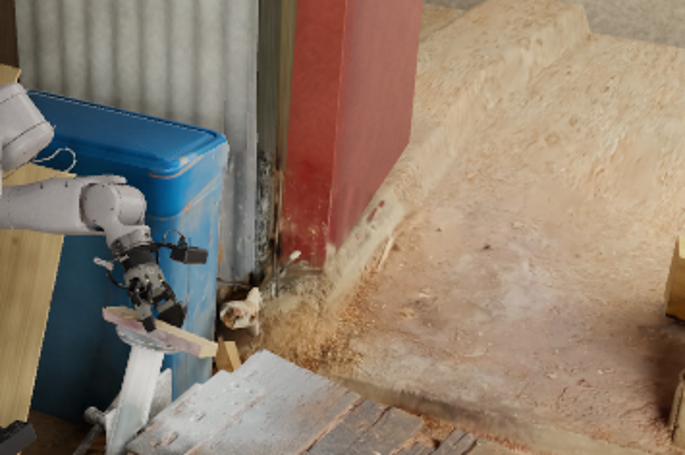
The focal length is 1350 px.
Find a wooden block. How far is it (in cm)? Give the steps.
Location: (176, 336)
Opposite edges: (103, 308), (215, 353)
Apparent span = sqrt((215 - 103)^2 + (353 - 308)^2) = 121 px
True span: about 22.3 cm
Distance from the camera = focal length * true span / apparent span = 1350 * 22.3 / 121 = 248.8 cm
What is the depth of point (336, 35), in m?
3.437
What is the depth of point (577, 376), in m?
3.689
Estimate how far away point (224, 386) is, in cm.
252.1
